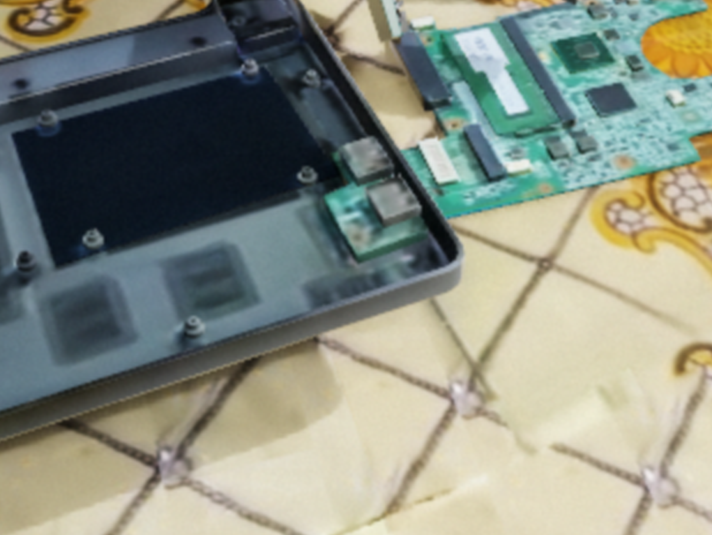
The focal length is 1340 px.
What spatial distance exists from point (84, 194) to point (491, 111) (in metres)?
0.173

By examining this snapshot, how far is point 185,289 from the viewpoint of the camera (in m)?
0.449

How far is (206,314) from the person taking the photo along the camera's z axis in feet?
1.447

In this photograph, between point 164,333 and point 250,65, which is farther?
point 250,65

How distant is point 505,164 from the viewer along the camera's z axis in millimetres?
531

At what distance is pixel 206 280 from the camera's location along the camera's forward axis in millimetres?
451

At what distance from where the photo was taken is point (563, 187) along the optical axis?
1.726ft

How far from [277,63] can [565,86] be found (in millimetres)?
127

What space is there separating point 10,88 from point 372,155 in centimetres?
13.8

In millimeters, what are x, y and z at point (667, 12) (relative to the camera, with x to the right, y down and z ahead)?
(142, -117, 602)

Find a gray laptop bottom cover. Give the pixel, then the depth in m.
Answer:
(93, 261), 0.457 m

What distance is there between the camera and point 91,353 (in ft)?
1.414

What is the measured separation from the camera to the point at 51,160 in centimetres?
49.0

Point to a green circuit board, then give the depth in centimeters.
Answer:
(593, 74), 57.3 centimeters

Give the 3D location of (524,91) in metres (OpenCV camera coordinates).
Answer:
(0.071, -0.075, 0.560)

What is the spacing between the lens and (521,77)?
0.566m

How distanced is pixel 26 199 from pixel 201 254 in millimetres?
68
